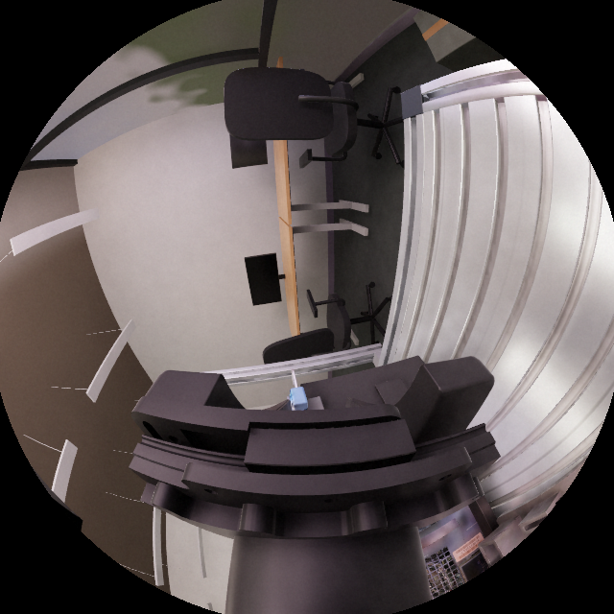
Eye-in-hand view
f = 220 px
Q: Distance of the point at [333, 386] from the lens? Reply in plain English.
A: The depth of the point at [333, 386] is 205 millimetres.
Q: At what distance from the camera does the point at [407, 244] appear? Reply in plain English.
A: The estimated depth of the point at [407, 244] from the camera is 261 millimetres.
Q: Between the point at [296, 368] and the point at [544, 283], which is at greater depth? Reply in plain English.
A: For the point at [296, 368] versus the point at [544, 283], the deeper object is the point at [296, 368].
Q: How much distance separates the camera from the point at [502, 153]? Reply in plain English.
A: The camera's distance to the point at [502, 153] comes out to 94 millimetres.
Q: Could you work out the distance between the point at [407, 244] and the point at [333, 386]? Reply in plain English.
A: From the point at [407, 244] to the point at [333, 386] it is 201 millimetres.
